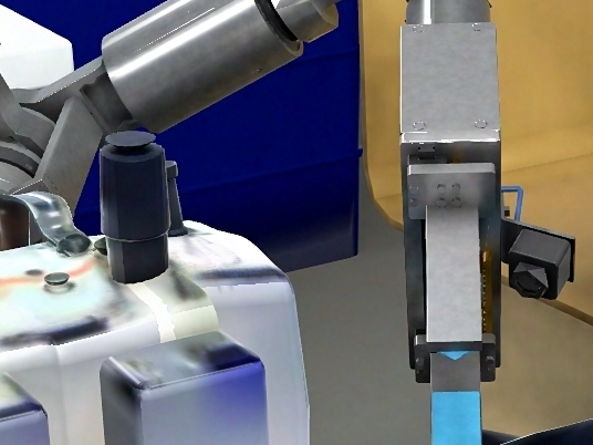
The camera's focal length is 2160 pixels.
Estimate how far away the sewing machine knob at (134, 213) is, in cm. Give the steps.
Real span: about 4.3 cm
Opposite edges: (132, 130), (137, 282)
Apparent span = sqrt((137 - 132)^2 + (282 - 130)^2) = 152 px
Depth = focal length * real span / apparent span = 2160 * 4.3 / 152 = 61.1 cm
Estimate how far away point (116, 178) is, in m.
0.595
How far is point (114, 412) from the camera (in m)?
0.581
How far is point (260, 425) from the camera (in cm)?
58.5
